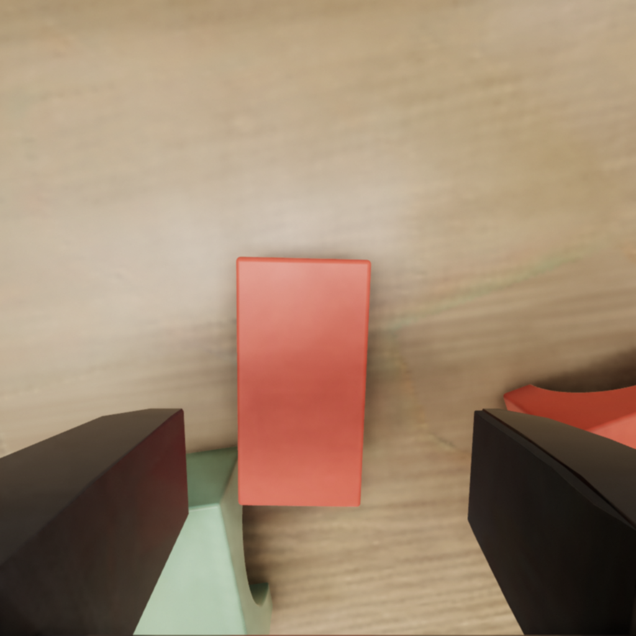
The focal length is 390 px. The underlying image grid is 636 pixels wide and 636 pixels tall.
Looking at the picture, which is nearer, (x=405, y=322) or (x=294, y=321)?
(x=294, y=321)

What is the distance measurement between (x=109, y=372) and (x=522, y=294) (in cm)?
12.8

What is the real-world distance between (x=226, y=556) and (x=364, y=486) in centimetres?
4.9

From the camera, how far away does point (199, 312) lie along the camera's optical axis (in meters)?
0.116

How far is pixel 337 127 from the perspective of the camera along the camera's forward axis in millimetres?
109

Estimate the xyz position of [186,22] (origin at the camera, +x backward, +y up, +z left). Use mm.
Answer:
(-104, 79, 35)

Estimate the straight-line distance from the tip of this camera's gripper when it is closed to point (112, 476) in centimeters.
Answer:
3.6

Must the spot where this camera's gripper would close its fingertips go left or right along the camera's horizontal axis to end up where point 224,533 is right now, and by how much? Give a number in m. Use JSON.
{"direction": "left", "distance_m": 0.024}

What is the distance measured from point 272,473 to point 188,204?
0.077m

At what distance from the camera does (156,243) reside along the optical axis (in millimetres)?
113

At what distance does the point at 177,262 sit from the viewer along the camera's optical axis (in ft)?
0.374

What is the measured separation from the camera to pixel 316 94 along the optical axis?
107mm

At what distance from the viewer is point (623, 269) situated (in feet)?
0.379

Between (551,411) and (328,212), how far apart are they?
0.267ft

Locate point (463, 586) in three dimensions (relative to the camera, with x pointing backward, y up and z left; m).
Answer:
(-0.132, -0.091, -0.050)

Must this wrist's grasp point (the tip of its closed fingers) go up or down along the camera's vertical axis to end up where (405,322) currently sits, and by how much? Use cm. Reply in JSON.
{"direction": "up", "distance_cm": 2.7}

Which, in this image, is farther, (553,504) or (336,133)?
(336,133)

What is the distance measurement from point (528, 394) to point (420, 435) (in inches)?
1.35

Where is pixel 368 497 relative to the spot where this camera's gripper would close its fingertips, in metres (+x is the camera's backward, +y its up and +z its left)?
(-0.058, -0.030, -0.015)

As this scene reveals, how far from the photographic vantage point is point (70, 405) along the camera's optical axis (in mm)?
120

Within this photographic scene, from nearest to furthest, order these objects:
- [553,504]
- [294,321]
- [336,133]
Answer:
[553,504] < [294,321] < [336,133]

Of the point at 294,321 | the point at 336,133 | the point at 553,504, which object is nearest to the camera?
the point at 553,504

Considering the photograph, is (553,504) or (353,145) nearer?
(553,504)

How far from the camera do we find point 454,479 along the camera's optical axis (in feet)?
0.412

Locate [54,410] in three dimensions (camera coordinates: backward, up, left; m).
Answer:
(-0.121, -0.029, 0.082)

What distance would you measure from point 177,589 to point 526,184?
0.143m

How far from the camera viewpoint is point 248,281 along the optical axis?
0.280 feet
